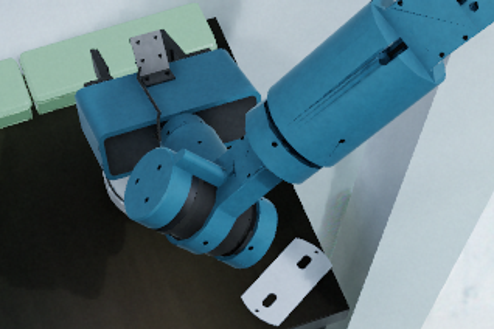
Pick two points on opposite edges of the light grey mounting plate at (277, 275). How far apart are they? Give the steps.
Physical span ~ 4.4 cm
Edges: (268, 265), (304, 297)
Apparent span = sqrt((304 - 268)**2 + (297 - 265)**2) = 48 px
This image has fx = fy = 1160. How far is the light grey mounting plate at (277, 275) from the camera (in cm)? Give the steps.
Depth = focal length * physical span / apparent span = 1160 * 4.4 / 48 = 106.3 cm
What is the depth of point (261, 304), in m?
1.04
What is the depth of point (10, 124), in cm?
112.5
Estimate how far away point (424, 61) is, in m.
0.71
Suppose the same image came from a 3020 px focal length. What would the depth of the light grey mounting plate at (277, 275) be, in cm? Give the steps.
Depth = focal length * physical span / apparent span = 3020 * 4.4 / 48 = 276.8 cm
